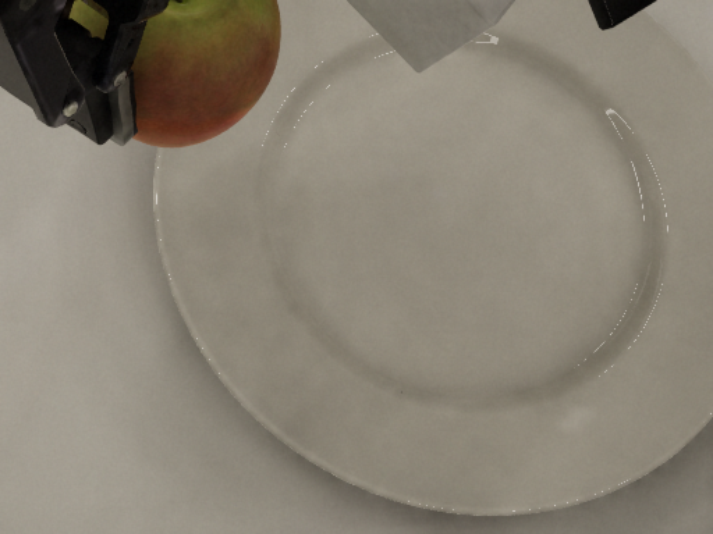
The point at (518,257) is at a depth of 38 centimetres.
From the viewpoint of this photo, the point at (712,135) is 39 centimetres away.
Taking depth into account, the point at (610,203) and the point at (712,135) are 5 centimetres apart.
